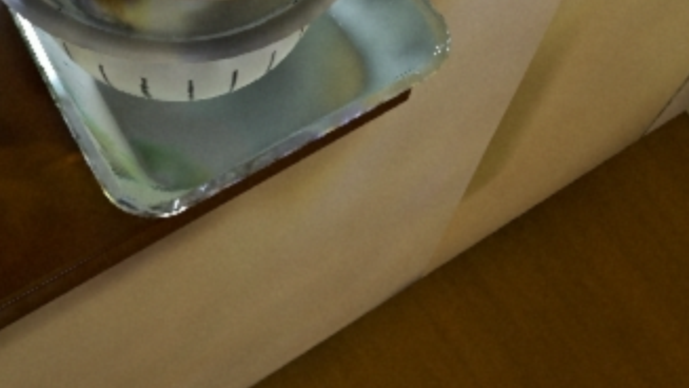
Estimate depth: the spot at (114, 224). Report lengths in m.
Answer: 0.72 metres
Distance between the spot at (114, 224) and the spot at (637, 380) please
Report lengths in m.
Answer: 1.33 metres
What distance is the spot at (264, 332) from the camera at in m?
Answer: 1.49 metres
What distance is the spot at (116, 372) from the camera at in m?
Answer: 1.21 metres
